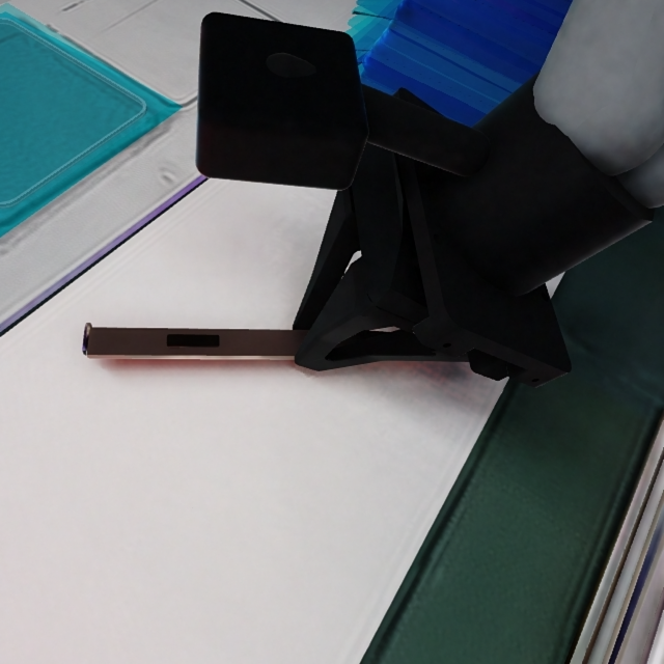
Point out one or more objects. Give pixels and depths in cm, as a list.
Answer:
- brown craft knife (227, 346): 27.0 cm

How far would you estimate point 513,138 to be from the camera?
0.590 ft

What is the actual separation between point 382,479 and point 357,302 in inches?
3.77

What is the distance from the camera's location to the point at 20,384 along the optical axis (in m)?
0.265

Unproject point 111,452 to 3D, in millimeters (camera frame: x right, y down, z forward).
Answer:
(-90, 49, 255)

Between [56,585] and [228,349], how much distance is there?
10.9 centimetres

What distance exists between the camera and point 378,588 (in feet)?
0.798

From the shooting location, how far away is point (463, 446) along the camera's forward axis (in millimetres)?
281

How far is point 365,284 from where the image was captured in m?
0.204

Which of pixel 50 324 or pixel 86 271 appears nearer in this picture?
pixel 50 324

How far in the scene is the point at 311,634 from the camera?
231mm

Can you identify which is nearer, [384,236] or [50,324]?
[384,236]

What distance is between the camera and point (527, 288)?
20.6 centimetres

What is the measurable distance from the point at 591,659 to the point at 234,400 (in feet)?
0.566

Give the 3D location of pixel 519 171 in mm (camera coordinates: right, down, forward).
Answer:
(53, -46, 179)

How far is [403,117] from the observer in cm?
17.1

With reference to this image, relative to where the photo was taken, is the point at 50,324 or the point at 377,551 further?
the point at 50,324

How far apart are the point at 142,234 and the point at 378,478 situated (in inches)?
6.58
